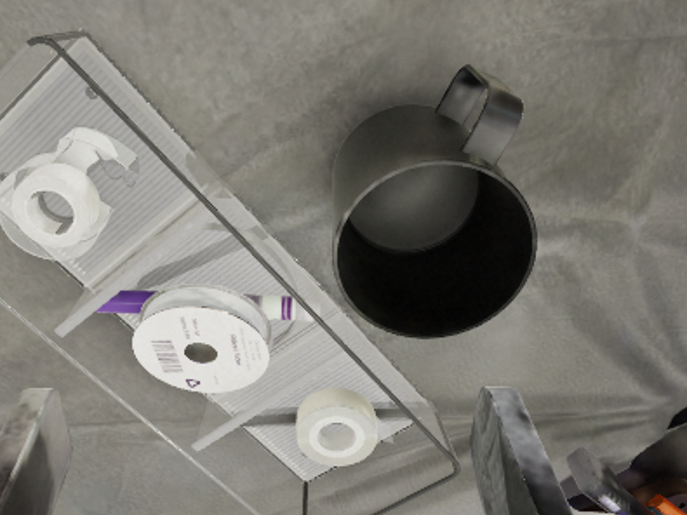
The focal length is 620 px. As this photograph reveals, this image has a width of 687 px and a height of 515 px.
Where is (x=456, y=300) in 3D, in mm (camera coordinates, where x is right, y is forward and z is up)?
(51, 296, -20)

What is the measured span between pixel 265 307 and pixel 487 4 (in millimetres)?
200

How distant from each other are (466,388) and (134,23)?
30.3 centimetres

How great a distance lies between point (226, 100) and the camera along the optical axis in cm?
33.0

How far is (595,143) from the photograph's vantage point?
1.151 feet

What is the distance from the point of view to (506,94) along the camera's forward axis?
0.830 feet

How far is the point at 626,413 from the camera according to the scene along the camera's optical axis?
0.440 meters

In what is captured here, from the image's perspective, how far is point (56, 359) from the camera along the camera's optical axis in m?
0.405

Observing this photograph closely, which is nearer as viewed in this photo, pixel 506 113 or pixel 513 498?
pixel 513 498

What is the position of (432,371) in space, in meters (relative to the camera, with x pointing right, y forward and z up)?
(0.057, 0.419, -0.076)

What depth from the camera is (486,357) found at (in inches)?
16.35

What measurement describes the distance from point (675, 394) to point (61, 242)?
1.313 ft

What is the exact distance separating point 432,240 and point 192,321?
14.0 centimetres

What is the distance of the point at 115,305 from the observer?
0.366 meters

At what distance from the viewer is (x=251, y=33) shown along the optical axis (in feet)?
1.035

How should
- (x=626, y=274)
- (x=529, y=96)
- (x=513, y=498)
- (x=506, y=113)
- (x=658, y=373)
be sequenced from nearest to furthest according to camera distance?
1. (x=513, y=498)
2. (x=506, y=113)
3. (x=529, y=96)
4. (x=626, y=274)
5. (x=658, y=373)

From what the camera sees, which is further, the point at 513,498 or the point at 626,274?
the point at 626,274
